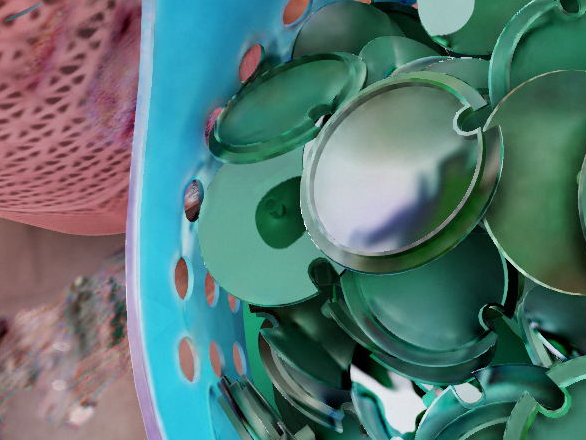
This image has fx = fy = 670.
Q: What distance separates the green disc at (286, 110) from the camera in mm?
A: 289 millimeters, roughly.
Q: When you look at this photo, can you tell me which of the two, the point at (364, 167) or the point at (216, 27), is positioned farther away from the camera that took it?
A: It would be the point at (216, 27).
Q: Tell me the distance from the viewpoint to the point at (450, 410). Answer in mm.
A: Somewhere near 248 millimeters.
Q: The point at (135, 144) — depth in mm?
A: It's roughly 263 millimeters from the lens.
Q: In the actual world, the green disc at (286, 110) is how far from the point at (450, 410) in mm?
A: I get 139 millimeters.
